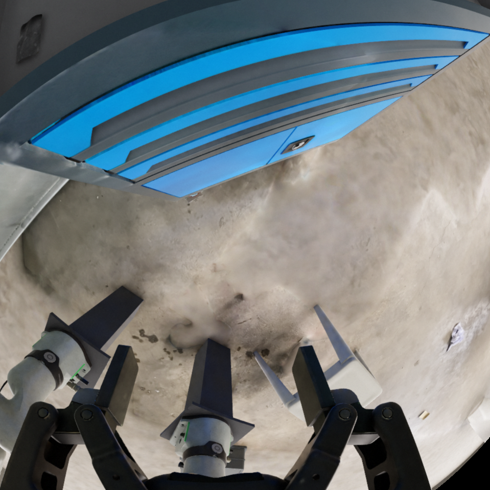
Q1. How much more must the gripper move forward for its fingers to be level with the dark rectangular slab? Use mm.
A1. About 107 millimeters

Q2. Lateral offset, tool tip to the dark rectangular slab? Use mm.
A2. 184 millimeters left

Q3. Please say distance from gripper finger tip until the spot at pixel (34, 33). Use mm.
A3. About 309 millimeters

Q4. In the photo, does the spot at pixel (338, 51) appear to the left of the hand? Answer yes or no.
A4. No

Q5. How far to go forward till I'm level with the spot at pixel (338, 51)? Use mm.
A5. About 174 millimeters

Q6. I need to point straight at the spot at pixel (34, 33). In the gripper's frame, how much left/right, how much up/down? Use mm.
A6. 180 millimeters left, 227 millimeters up

